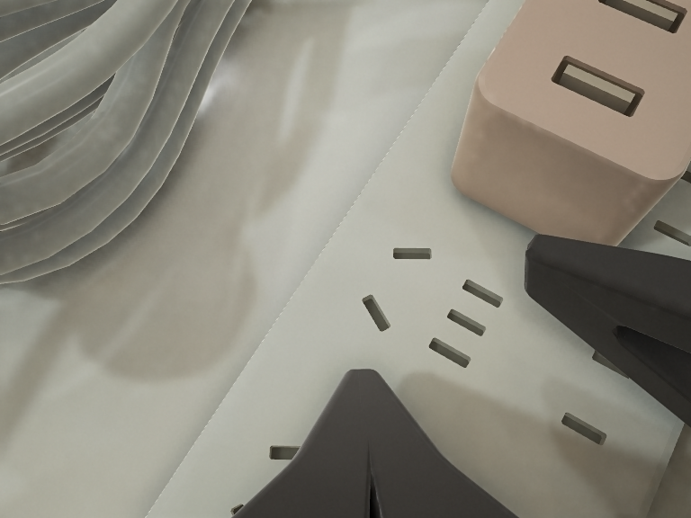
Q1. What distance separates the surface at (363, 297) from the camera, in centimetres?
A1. 12.0 cm

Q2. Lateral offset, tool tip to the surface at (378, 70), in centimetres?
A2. Right 0.6 cm

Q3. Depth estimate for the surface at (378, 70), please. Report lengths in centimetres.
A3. 17.6 cm

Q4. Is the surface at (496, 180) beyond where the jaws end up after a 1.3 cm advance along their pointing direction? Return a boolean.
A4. True

